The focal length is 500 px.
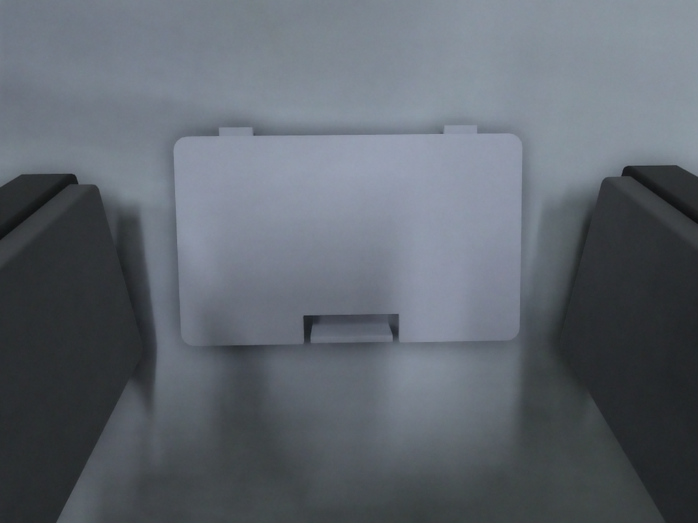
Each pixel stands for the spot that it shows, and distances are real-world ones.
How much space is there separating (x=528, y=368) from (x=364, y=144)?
0.046 m

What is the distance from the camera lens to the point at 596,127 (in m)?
0.076

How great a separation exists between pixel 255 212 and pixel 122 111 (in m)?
0.025

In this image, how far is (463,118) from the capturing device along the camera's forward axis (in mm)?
76

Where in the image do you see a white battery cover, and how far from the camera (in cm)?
(253,277), 7.3 cm

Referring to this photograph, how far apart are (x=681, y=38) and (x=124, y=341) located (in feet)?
0.298

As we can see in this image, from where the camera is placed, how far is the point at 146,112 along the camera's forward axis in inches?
2.94

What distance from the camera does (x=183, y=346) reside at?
82 mm

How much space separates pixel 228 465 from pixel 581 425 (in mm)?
61

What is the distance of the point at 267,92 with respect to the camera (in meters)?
0.074

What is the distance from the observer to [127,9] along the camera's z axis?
0.235 feet

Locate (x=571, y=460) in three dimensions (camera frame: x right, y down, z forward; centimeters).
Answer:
(3.9, 3.5, 8.7)

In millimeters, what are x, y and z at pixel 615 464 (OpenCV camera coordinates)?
(46, 36, 88)

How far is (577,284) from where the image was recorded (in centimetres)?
6.9

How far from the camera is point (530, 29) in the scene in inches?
2.89
